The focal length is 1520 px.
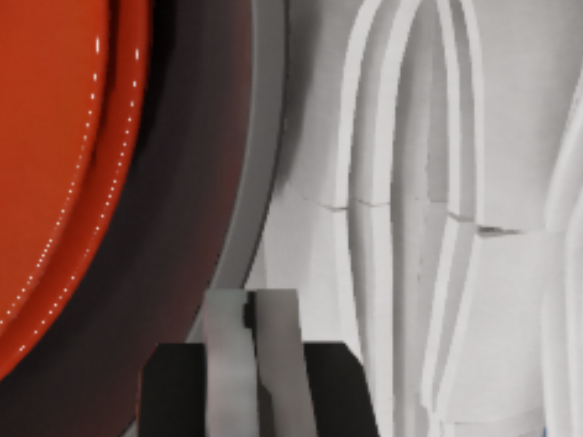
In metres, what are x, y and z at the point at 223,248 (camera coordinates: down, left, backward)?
(0.006, 0.013, -0.293)

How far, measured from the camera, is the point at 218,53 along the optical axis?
30.6cm

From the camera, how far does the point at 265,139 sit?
28.3cm

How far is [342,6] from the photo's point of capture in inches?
11.31

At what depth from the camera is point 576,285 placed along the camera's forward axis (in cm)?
29.2

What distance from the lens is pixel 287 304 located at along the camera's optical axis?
167mm

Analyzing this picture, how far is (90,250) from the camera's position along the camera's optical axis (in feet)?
1.058

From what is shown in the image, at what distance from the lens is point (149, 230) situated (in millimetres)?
333

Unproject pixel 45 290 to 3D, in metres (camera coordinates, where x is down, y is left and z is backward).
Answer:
(0.016, 0.054, -0.328)

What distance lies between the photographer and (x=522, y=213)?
0.285 meters

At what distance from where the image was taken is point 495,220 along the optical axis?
0.285 meters
